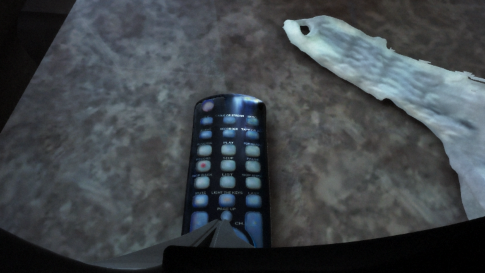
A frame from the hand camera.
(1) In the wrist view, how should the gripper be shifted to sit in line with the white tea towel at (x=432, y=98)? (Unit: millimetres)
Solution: 145mm right, then 26mm up
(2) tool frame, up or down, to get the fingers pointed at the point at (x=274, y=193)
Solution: Down
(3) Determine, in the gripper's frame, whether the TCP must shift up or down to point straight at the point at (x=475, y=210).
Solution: Down
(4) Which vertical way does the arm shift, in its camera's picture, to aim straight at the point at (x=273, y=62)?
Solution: Up
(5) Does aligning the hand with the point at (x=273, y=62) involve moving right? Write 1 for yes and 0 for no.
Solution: 1
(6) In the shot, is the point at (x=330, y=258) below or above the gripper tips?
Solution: Below
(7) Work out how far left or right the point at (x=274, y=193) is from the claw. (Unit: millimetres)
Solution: 30mm right
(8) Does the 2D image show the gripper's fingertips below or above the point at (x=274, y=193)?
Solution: Below
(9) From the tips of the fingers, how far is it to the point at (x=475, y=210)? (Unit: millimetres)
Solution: Approximately 152mm
